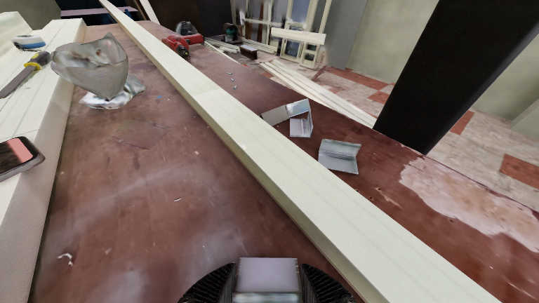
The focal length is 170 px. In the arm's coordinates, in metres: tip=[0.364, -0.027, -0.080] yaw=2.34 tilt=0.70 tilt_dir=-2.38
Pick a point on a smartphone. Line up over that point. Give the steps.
Smartphone: pixel (12, 161)
Going straight down, the gripper lands at: (268, 279)
Gap right in the image ~ -0.297 m
Gap up in the image ~ 0.104 m
Image right, in the arm's axes = (cos(yaw), sin(yaw)) = (cos(2.34), sin(2.34)) = (-0.696, 0.718)
Image up, in the arm's axes = (-sin(yaw), cos(yaw)) = (-0.718, -0.696)
Move = gap right * image right + gap up * image up = -0.297 * (-0.696, 0.718) + 0.104 * (-0.718, -0.696) = (0.132, -0.286) m
Goal = tip + move = (0.364, -0.027) + (0.132, -0.286) = (0.496, -0.313) m
Length of the move = sqrt(0.132**2 + (-0.286)**2) = 0.315 m
Already lined up (within 0.02 m)? 0.315 >= 0.02, so no
